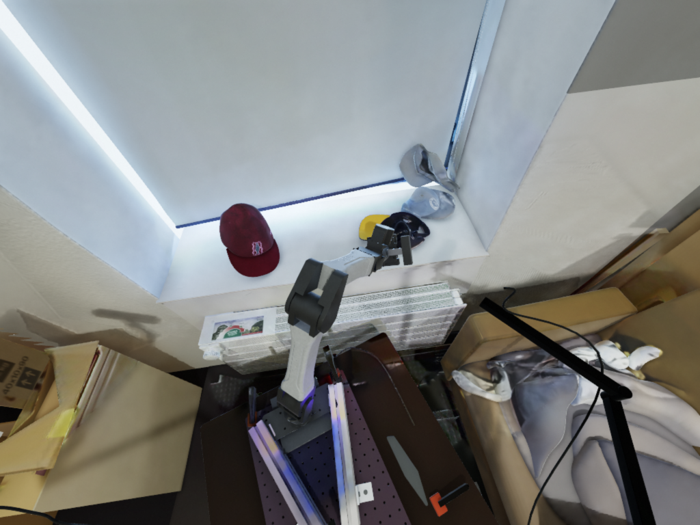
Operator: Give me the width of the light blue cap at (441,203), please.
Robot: around 13.0 cm
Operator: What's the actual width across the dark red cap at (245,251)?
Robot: around 17.4 cm
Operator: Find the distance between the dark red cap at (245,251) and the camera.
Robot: around 95.8 cm
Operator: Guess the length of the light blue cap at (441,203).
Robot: around 19.8 cm
